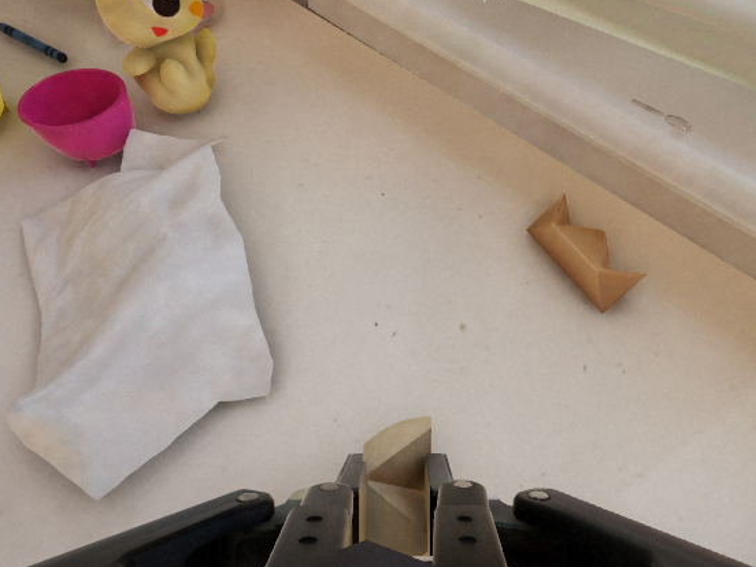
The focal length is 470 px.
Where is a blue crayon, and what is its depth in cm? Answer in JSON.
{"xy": [45, 48], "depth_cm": 35.7}
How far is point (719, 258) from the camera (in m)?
0.272
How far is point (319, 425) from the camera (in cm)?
21.0
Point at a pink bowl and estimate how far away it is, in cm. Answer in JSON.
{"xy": [82, 108], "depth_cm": 31.0}
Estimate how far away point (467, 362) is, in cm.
22.9
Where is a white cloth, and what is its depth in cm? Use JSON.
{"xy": [154, 334], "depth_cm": 20.0}
